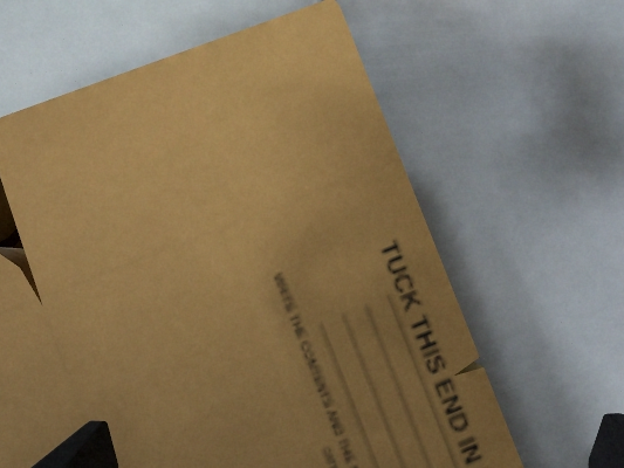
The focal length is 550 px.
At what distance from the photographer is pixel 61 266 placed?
14.9cm

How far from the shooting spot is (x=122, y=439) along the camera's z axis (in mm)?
148

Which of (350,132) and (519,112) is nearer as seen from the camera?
(350,132)

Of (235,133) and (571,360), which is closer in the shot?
(235,133)

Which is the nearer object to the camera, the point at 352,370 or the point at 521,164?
the point at 352,370

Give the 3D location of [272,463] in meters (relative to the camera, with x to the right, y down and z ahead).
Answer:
(-0.011, 0.062, 0.149)

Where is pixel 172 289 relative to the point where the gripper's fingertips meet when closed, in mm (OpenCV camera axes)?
(-45, -23, 49)

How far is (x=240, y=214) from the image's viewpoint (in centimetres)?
15.2

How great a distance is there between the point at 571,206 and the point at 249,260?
164 mm

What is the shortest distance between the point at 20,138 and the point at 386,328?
112mm

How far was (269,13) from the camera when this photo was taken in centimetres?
24.4

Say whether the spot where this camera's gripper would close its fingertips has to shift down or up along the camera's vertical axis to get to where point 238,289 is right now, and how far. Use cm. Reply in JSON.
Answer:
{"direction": "up", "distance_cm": 2.3}

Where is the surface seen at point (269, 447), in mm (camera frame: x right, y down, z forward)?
(-11, 58, 149)

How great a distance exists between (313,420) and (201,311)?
0.042m

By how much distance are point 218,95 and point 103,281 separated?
0.195ft

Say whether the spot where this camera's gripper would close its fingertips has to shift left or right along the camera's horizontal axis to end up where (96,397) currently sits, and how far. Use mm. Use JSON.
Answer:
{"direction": "left", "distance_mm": 65}

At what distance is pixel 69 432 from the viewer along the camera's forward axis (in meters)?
0.147

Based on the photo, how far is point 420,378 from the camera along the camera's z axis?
151 millimetres

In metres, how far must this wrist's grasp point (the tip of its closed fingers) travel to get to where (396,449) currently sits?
0.056

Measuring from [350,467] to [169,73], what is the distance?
119mm

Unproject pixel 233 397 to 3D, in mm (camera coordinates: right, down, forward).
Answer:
(-21, 44, 149)

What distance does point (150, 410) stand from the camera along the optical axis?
0.148m

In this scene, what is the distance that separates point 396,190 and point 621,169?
0.149m

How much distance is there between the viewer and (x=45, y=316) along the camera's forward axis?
149 mm

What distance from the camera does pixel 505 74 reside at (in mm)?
246
